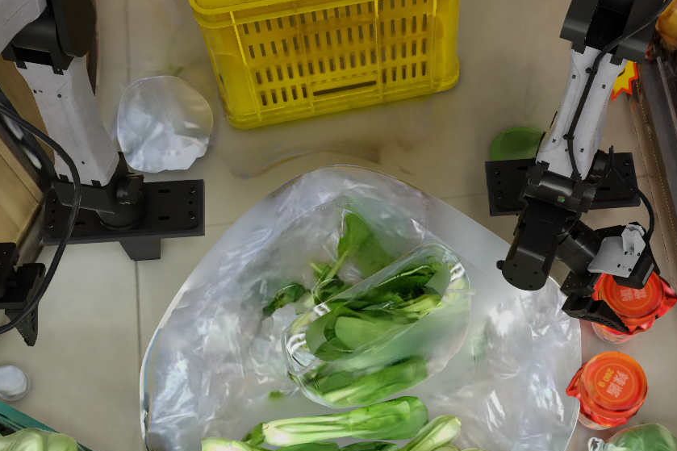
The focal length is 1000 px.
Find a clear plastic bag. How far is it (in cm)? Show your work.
Position in the image: (394, 365)
Endpoints: (299, 384), (469, 285)
Span in pixels = √((469 − 299)² + (384 − 285)²) = 197 px
Real span ≈ 24.9 cm
Distance from the camera = focal length × real span ÷ span in pixels = 1000 × 24.9 ÷ 197 = 126.4 cm
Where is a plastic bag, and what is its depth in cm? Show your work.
Position in the image: (184, 119)
Endpoints: (117, 124), (212, 124)
Span in pixels = 212 − 117 = 95 px
Real span ≈ 14.3 cm
Distance from the camera = focal length × real span ÷ span in pixels = 1000 × 14.3 ÷ 95 = 150.5 cm
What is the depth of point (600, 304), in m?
1.27
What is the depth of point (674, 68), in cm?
150.0
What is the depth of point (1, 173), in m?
1.32
